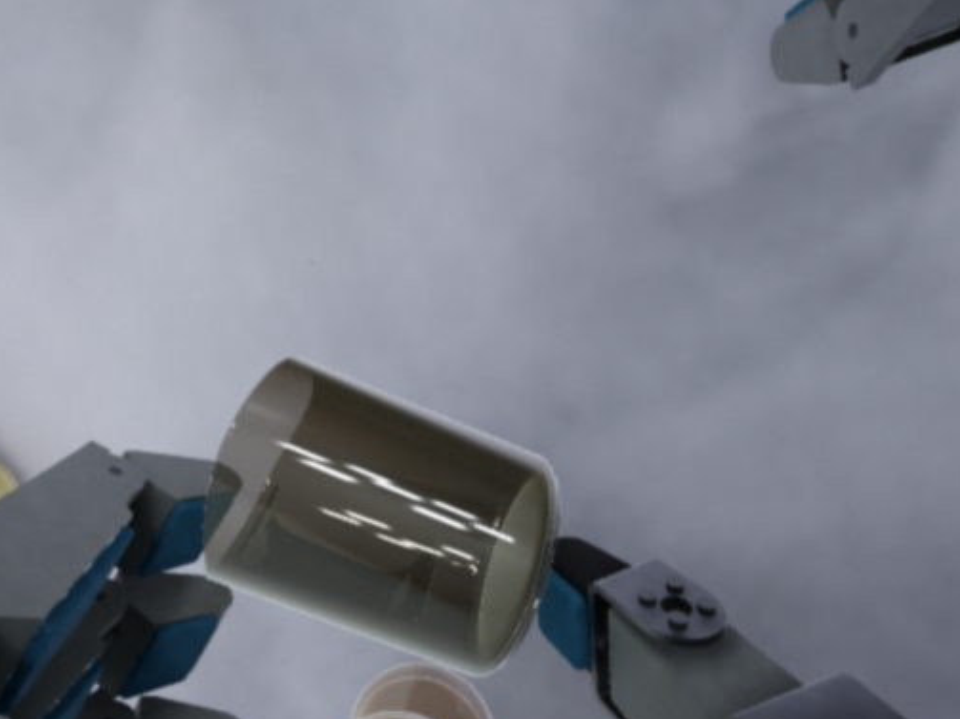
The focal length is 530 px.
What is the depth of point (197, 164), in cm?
23.3
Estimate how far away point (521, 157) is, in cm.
20.2
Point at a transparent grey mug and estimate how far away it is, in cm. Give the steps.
Position in the image: (392, 506)
Edge pixels: (217, 454), (547, 576)
Apparent size = √((547 - 217)² + (576 - 454)²) = 352 px
Real size ≈ 8.5 cm
Depth = focal length · real size / apparent size = 530 · 8.5 / 352 = 12.8 cm
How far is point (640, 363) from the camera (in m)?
0.206
